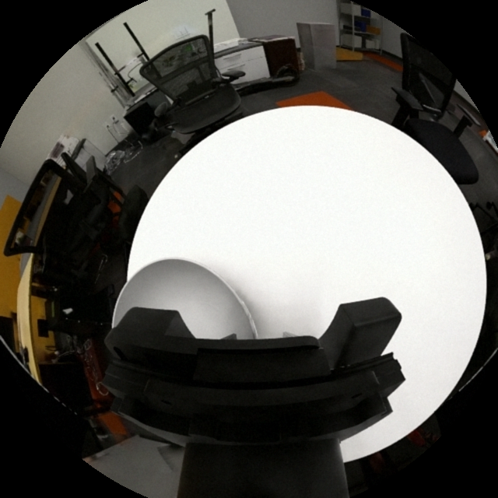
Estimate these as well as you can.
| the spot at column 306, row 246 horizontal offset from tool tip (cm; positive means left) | -5.5 |
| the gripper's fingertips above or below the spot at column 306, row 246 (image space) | below |
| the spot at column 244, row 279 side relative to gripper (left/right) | left |
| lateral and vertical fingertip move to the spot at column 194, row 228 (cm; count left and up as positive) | (8.7, 5.8) |
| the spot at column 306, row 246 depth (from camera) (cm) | 20.5 |
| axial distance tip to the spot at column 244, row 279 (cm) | 7.3 |
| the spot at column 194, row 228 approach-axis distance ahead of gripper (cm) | 13.3 |
